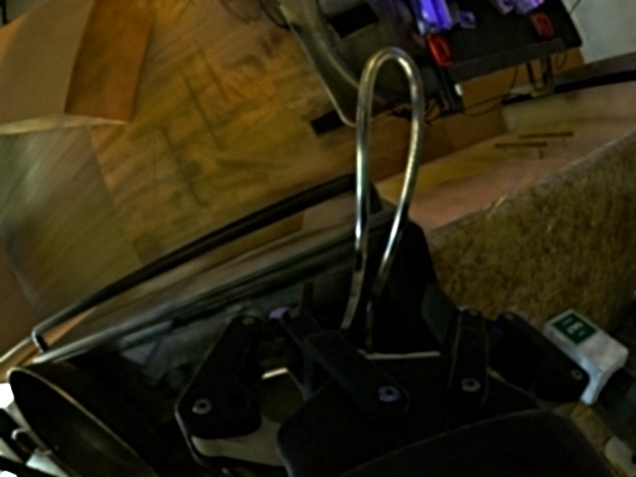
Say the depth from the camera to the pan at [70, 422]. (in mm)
327 mm
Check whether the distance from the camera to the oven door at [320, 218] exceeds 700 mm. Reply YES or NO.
NO
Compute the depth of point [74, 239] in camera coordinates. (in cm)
120 cm
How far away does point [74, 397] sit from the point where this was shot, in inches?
9 in
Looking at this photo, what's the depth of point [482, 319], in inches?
4 in
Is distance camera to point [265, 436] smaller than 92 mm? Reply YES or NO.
YES
